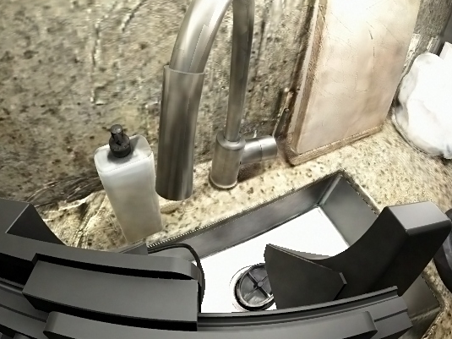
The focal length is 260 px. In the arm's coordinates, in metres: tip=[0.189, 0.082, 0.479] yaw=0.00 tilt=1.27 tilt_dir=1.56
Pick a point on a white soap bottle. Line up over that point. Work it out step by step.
White soap bottle: pixel (132, 213)
Going straight down, the gripper lands at: (192, 320)
Error right in the image ≈ -0.087 m
Error up in the image ≈ 0.101 m
Image right, in the arm's axes = (cos(yaw), sin(yaw)) = (cos(0.00), sin(0.00)) = (1.000, 0.000)
Image up, in the arm's axes = (-sin(yaw), cos(yaw)) = (0.000, 1.000)
Move = error right × image right + error up × image up = -0.087 × (1.000, 0.000) + 0.101 × (0.000, 1.000) = (-0.087, 0.101) m
Goal = tip + move = (0.189, 0.082) + (-0.087, 0.101) = (0.102, 0.183) m
Length of the move = √((-0.087)² + 0.101²) = 0.133 m
Lined up already (within 0.02 m)? 0.133 ≥ 0.02, so no
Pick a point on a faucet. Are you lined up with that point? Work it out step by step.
Faucet: pixel (262, 149)
Going straight down, the gripper lands at: (192, 320)
Error right in the image ≈ 0.101 m
Error up in the image ≈ 0.237 m
Image right, in the arm's axes = (cos(yaw), sin(yaw)) = (cos(0.00), sin(0.00)) = (1.000, 0.000)
Image up, in the arm's axes = (-sin(yaw), cos(yaw)) = (0.000, 1.000)
Move = error right × image right + error up × image up = 0.101 × (1.000, 0.000) + 0.237 × (0.000, 1.000) = (0.101, 0.237) m
Goal = tip + move = (0.189, 0.082) + (0.101, 0.237) = (0.290, 0.319) m
Length of the move = √(0.101² + 0.237²) = 0.258 m
Lined up (within 0.02 m)? 0.258 ≥ 0.02, so no
